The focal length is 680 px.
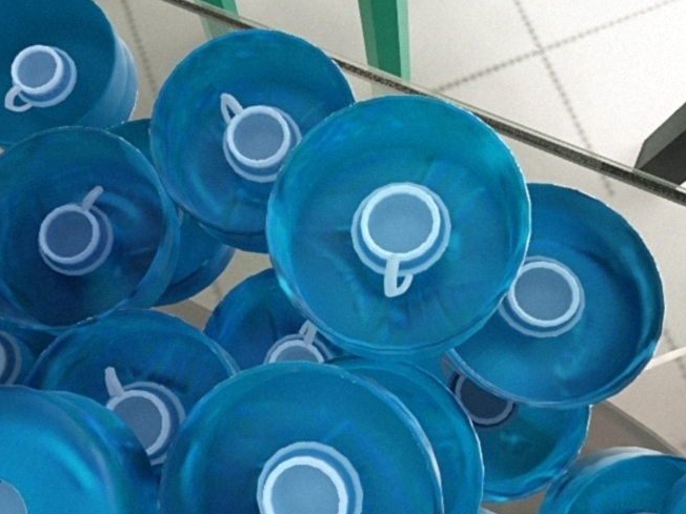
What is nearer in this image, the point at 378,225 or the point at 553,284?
the point at 378,225

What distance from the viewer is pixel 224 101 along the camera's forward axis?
18.6 cm

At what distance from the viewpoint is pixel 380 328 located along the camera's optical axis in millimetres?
164

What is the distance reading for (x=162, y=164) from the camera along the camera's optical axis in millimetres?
183

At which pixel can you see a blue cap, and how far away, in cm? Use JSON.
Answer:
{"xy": [378, 253], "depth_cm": 15.0}

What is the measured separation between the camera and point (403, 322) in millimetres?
164

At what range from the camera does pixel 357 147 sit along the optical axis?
0.169 metres

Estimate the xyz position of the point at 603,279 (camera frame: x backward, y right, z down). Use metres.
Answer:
(-0.189, 0.072, 0.006)

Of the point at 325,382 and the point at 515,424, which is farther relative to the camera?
the point at 515,424

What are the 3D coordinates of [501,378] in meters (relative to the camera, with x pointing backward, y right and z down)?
(-0.184, 0.043, 0.033)

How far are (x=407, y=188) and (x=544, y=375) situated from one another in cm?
7.0

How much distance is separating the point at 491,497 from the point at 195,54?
144 mm

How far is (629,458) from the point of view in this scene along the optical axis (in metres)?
0.182

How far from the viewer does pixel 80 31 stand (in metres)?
0.241

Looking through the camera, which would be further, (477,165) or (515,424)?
(515,424)

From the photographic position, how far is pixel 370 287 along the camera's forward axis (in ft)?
0.545

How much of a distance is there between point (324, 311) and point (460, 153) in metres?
0.051

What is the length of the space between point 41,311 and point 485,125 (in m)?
0.135
